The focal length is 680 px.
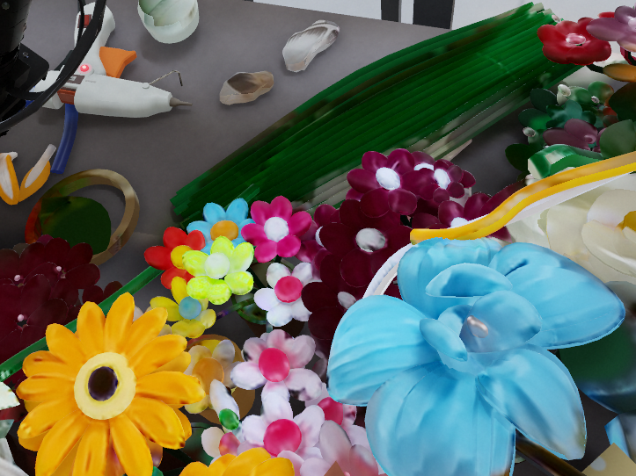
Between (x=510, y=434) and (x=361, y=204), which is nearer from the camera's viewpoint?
(x=510, y=434)

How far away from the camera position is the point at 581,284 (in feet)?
0.859

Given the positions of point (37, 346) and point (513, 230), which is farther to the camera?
point (37, 346)

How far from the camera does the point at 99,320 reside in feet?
1.101

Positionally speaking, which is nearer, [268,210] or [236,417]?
[236,417]

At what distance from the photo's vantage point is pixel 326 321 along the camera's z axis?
1.156 feet

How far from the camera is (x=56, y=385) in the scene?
32.1cm

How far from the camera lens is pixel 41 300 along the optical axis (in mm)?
397

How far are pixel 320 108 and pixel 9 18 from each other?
9.72 inches

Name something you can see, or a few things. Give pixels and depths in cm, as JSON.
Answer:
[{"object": "yellow white strip", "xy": [544, 196], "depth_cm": 29.0}, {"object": "multicolour small flower bouquet", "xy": [219, 243], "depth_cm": 37.1}, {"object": "blue flower", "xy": [440, 406], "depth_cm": 23.3}]

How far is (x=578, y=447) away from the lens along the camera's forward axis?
0.730ft

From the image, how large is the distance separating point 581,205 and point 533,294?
63 millimetres

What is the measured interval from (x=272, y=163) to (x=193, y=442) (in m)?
0.219

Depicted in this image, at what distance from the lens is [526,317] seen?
24.2 cm

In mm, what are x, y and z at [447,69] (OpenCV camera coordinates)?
(99, -130, 529)

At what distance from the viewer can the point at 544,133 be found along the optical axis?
16.83 inches

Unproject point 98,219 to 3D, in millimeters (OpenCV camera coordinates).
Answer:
(-169, -14, 517)

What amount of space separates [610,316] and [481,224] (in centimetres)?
6.3
